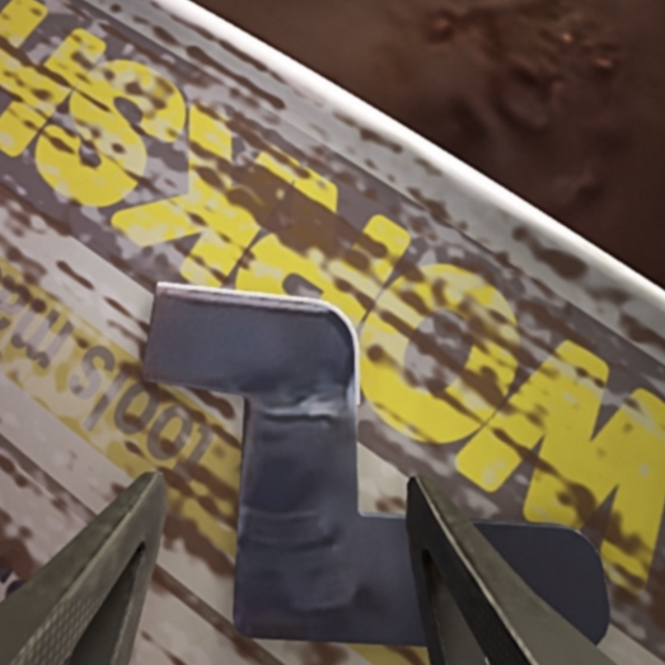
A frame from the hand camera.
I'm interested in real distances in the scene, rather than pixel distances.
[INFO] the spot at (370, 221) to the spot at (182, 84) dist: 9 cm
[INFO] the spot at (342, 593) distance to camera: 12 cm
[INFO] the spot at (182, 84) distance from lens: 12 cm
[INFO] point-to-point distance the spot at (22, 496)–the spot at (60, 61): 16 cm
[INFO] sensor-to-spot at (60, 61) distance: 12 cm
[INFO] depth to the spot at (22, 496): 11 cm
